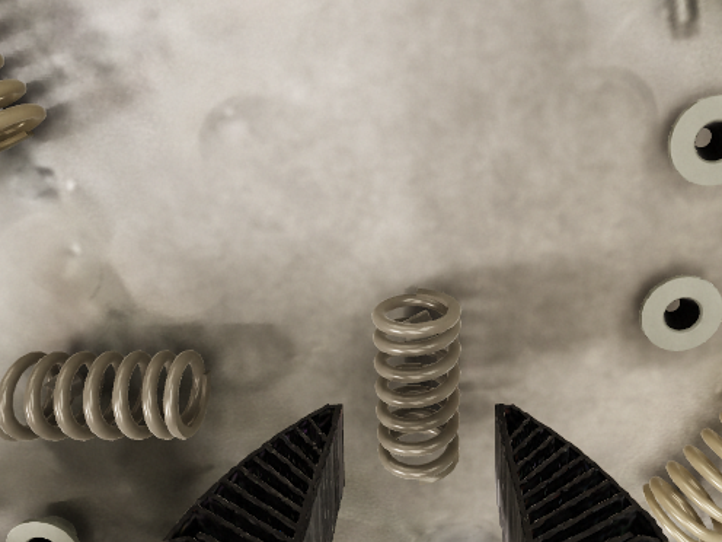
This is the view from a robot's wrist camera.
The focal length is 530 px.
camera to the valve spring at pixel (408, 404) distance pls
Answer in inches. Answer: 5.9 in.
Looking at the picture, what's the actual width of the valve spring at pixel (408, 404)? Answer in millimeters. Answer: 25 mm.
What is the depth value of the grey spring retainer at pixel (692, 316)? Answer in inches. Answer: 6.5 in.
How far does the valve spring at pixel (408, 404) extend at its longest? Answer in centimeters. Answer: 5.4 cm.
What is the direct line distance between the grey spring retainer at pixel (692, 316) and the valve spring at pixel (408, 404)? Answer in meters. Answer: 0.092 m.
